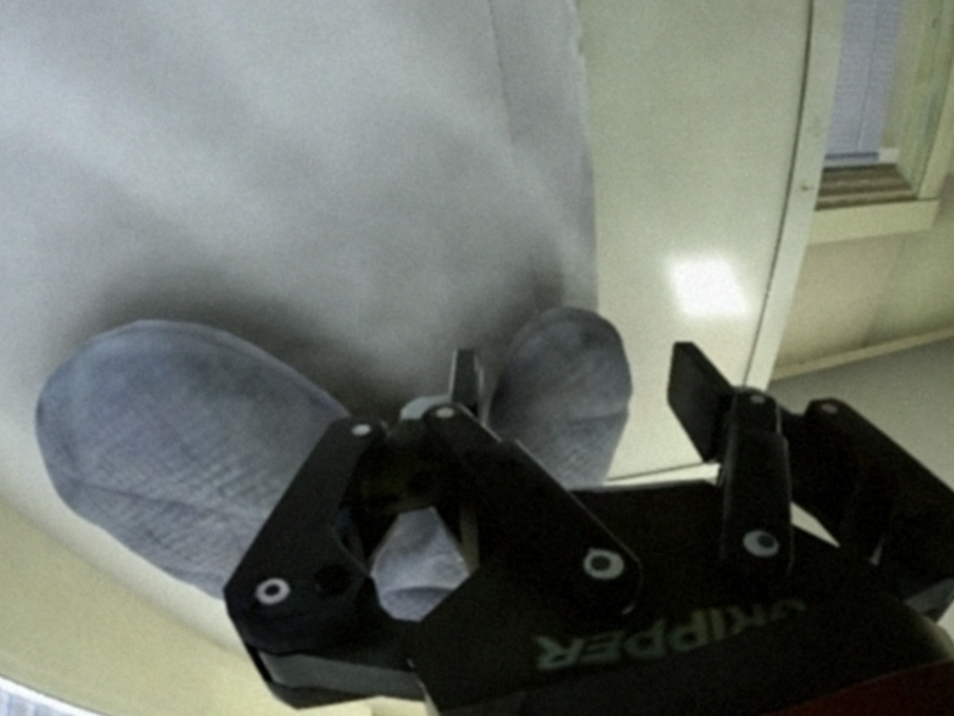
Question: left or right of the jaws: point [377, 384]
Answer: left

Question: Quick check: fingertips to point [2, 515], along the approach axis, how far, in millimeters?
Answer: 11mm

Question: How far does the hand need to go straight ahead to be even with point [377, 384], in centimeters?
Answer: 1.0cm

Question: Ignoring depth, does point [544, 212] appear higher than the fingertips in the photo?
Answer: yes

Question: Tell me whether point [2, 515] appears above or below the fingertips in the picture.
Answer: below

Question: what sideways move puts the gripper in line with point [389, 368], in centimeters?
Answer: left by 6.0cm

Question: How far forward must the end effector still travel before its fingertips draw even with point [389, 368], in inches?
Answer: 0.3in

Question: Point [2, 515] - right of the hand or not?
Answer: no

